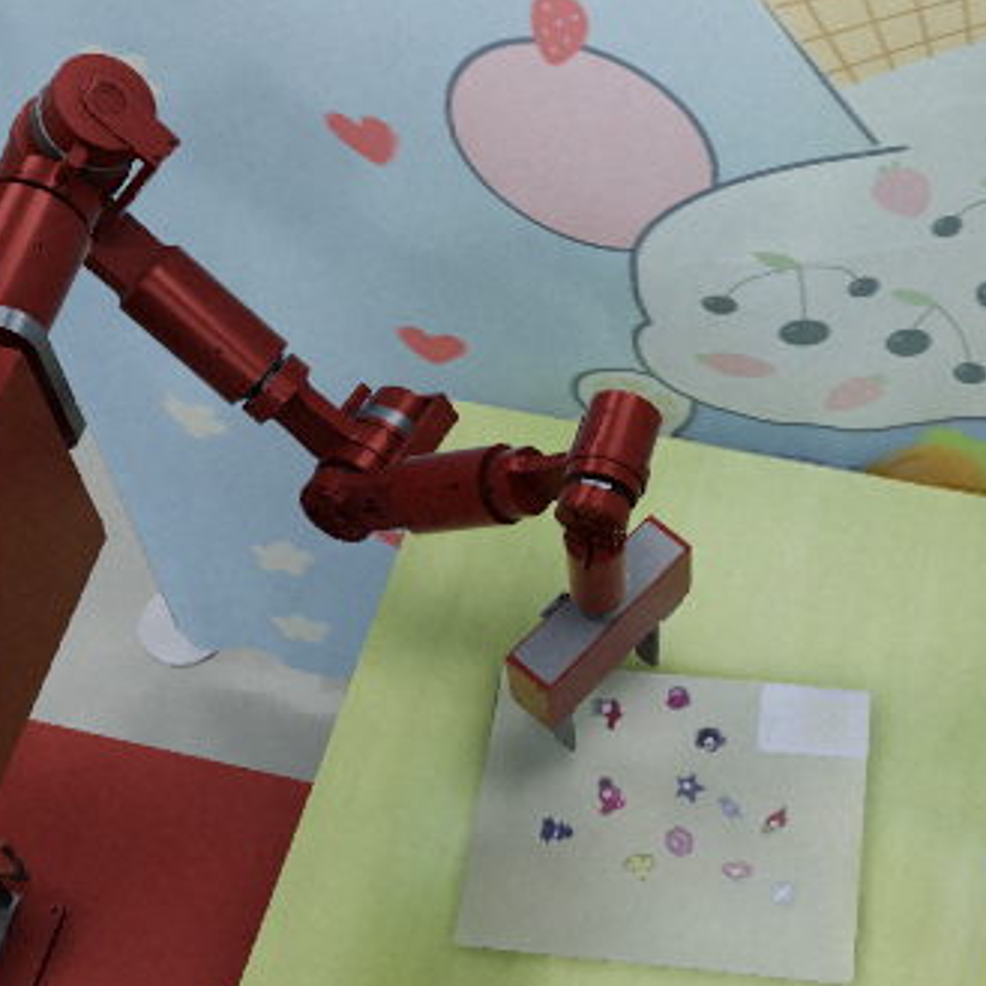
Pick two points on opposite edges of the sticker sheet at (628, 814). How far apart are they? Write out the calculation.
Real size ≈ 31.9 cm
Endpoints: (476, 799), (862, 838)
Size in pixels = √((862 - 476)² + (838 - 799)²) = 388 px
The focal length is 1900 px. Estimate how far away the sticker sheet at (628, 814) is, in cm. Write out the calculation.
Depth = focal length · real size / size in pixels = 1900 · 31.9 / 388 = 156.2 cm
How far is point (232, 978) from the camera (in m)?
1.989
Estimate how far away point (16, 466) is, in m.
1.206
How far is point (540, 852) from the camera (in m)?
1.553
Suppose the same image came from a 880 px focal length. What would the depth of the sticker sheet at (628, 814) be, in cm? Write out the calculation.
Depth = focal length · real size / size in pixels = 880 · 31.9 / 388 = 72.4 cm
